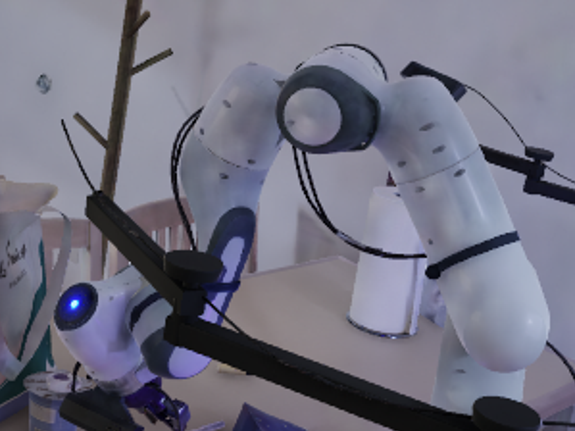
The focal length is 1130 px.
range to pixel (568, 295) = 2.44m
pixel (49, 199) ↔ pixel (568, 295) distance = 1.17m
which farther pixel (183, 97) or pixel (49, 199) = pixel (183, 97)
depth to pixel (185, 91) = 3.11m
distance from pixel (87, 12) to pixel (183, 97) = 0.47m
line length pixel (285, 16) to pixel (185, 91) = 0.41m
pixel (258, 262) distance to camera = 3.01m
pixel (285, 16) vs pixel (87, 12) nearer = pixel (285, 16)
